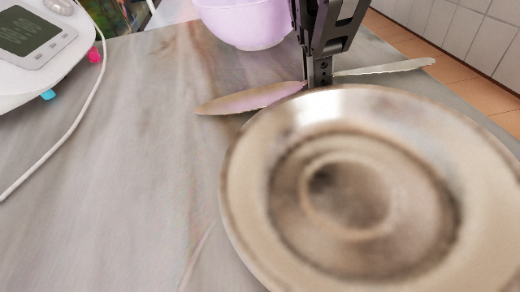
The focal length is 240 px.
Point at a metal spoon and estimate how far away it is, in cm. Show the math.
Location: (243, 105)
Edge pixels: (195, 113), (302, 86)
Size in pixels = √((302 - 195)² + (113 - 86)²) = 110 px
Real size ≈ 10.5 cm
Distance = focal length × real size / size in pixels = 240 × 10.5 / 110 = 22.9 cm
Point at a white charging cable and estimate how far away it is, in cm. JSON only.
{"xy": [2, 199], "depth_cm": 19.3}
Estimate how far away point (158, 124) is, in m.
0.235
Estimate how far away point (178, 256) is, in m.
0.140
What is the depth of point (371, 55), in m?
0.263
